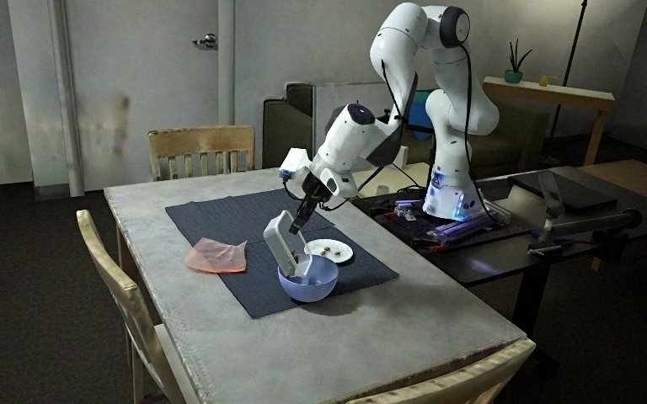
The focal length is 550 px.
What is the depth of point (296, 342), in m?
1.22
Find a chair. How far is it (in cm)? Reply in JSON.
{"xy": [157, 144], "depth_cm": 207.5}
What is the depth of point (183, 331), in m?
1.23
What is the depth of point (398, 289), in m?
1.45
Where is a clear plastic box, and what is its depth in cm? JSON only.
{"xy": [281, 253], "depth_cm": 130.7}
